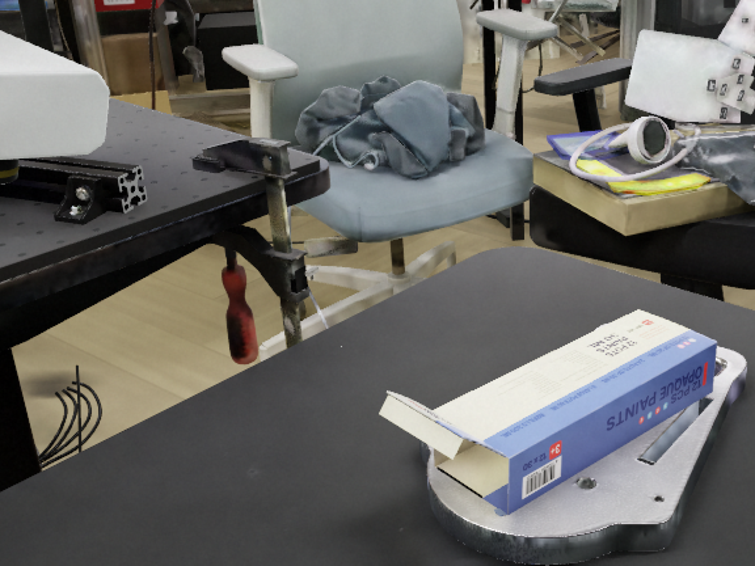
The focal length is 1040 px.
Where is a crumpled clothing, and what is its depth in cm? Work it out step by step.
Location: (374, 131)
Edge pixels: (304, 110), (486, 141)
Span in pixels = √((486 − 304)² + (141 − 110)²) = 185 px
Physical span ≈ 37.9 cm
Depth = focal length × physical span ÷ span in pixels = 1040 × 37.9 ÷ 185 = 213.1 cm
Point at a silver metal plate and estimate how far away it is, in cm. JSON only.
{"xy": [620, 509], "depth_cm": 63.4}
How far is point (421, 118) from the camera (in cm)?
206.4
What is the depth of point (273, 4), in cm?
218.0
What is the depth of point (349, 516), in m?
0.671
